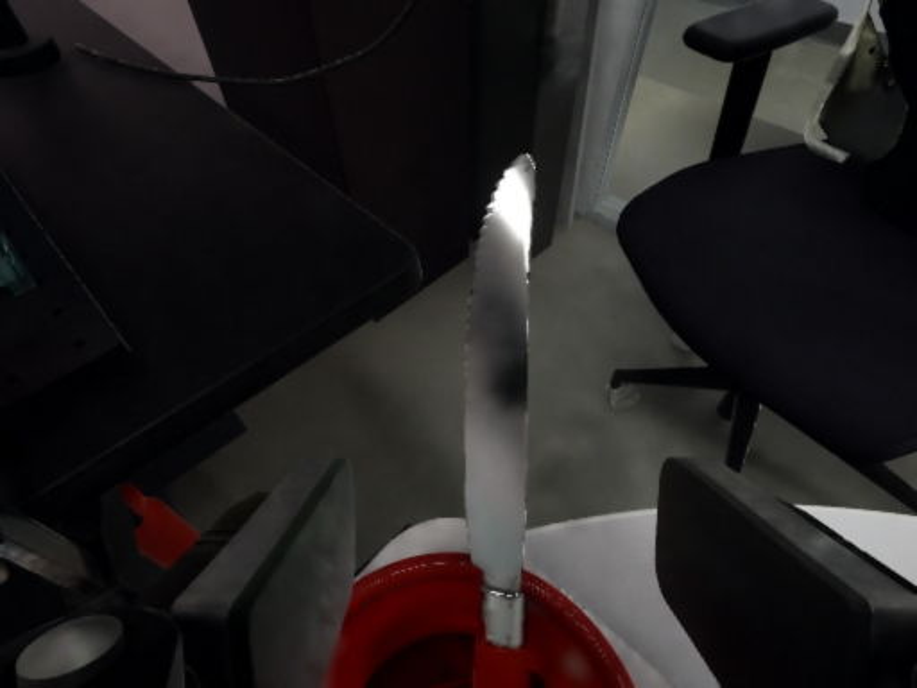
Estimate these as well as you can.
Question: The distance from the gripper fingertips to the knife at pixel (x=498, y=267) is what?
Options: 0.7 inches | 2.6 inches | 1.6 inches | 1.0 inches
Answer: 2.6 inches

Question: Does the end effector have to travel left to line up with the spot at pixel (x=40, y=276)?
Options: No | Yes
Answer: Yes

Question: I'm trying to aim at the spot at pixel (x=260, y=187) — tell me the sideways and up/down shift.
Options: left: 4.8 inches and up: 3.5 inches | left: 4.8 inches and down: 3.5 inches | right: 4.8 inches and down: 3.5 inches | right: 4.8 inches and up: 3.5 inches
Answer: left: 4.8 inches and up: 3.5 inches

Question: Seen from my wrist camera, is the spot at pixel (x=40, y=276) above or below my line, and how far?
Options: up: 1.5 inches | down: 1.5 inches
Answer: up: 1.5 inches

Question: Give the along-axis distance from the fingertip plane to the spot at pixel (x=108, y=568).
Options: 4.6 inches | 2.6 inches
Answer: 4.6 inches

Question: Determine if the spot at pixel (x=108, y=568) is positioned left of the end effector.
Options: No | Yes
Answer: Yes

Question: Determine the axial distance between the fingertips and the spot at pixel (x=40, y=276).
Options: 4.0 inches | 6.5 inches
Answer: 6.5 inches

